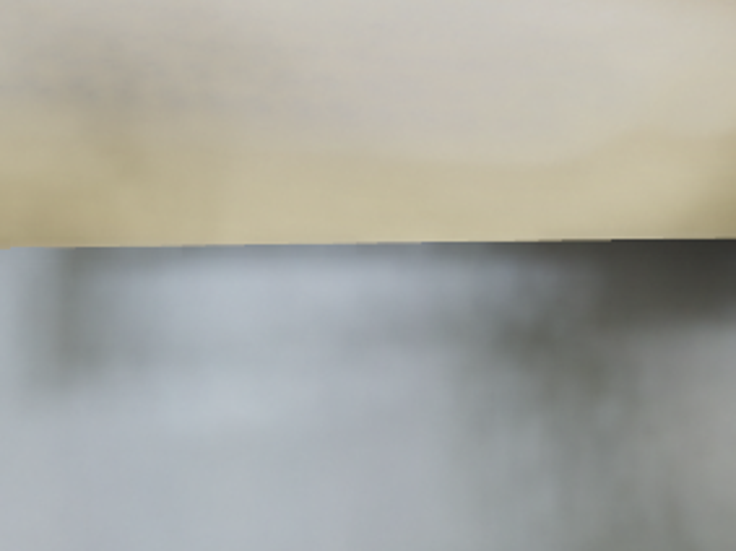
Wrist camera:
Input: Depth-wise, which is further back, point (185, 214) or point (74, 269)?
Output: That would be point (74, 269).
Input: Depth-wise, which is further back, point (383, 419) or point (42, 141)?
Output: That would be point (383, 419).
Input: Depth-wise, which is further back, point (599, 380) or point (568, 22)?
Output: That would be point (599, 380).
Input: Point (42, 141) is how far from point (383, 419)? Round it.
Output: Approximately 0.07 m.
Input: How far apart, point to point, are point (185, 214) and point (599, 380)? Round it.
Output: Straight line: 0.06 m.
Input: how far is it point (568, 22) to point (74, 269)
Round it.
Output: Somewhere around 0.11 m.
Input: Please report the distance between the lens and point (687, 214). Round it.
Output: Estimated at 0.16 m.
